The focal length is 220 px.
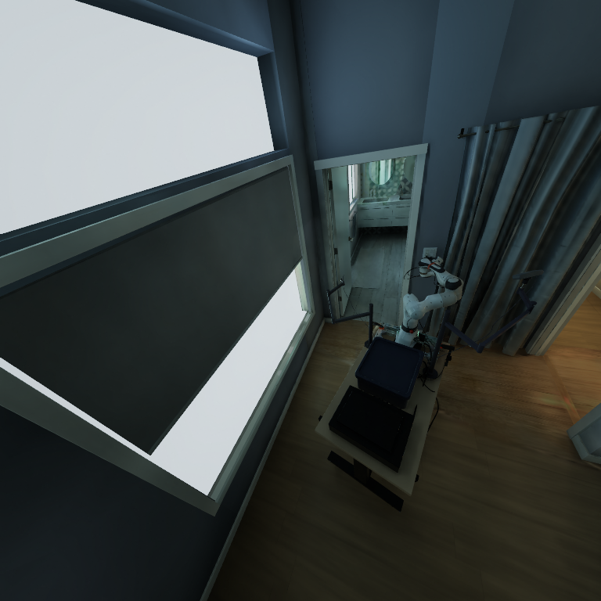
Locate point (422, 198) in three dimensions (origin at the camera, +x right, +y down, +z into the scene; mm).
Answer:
(1088, -913, 1977)

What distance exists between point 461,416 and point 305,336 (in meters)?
1.706

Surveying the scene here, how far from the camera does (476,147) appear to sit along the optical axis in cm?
158.6

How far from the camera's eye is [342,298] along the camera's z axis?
3243 millimetres

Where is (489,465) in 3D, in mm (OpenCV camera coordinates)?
(1512, 1318, 1769)

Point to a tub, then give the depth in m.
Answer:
(375, 375), 1.570 m

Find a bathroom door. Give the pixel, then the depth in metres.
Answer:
(340, 246), 2.908 metres

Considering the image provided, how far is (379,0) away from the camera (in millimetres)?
1411

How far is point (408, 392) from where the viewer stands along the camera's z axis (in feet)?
4.659

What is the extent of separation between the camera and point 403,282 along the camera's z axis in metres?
2.541

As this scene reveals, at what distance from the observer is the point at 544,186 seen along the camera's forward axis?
1580 mm

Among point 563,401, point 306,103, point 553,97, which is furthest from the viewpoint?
point 563,401

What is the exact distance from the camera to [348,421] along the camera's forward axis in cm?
140.2

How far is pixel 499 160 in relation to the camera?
161.3 cm

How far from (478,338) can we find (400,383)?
1633 mm

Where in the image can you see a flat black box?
[364,410]

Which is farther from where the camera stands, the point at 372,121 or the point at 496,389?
the point at 496,389

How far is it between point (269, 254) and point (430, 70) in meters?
1.674

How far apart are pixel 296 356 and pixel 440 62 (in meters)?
2.634

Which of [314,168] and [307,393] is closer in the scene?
[314,168]

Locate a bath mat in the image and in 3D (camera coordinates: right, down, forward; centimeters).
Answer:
[364, 278], at (118.1, -39.9, 409.5)
